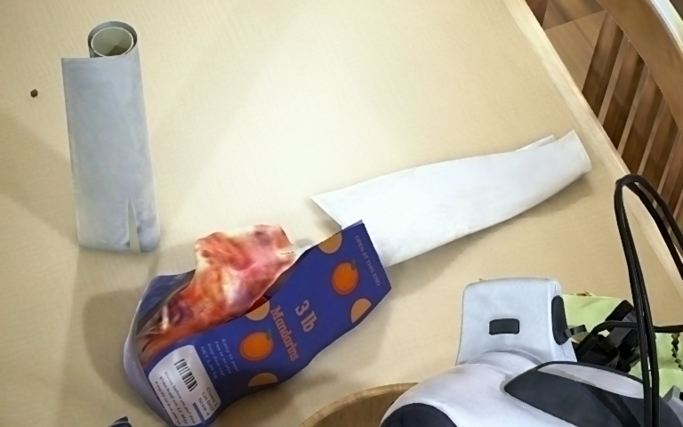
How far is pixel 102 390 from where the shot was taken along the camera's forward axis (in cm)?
225.0

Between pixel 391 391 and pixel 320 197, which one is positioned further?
pixel 320 197

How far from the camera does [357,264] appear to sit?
2265mm

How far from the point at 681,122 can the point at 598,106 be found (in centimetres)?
23.0

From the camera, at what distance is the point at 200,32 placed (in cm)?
254.8

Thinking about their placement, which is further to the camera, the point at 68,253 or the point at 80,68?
the point at 68,253

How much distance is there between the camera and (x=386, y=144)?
2442mm

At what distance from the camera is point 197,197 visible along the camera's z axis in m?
2.40

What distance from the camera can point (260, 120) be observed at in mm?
2466

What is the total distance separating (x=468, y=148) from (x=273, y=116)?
20.4cm

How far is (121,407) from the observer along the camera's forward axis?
7.342ft

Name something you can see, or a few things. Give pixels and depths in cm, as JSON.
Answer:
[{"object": "white upright roll", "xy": [95, 157], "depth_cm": 224.6}]

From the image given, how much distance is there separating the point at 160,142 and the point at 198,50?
0.13 meters

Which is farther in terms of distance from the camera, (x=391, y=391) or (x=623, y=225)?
(x=391, y=391)

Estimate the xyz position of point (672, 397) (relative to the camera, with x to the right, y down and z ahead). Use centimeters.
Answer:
(21.2, 11.8, 153.7)

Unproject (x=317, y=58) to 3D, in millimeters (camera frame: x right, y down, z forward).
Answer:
(-26, -163, 2521)

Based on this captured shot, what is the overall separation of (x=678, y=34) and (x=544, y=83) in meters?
0.17

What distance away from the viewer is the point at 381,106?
8.123 ft
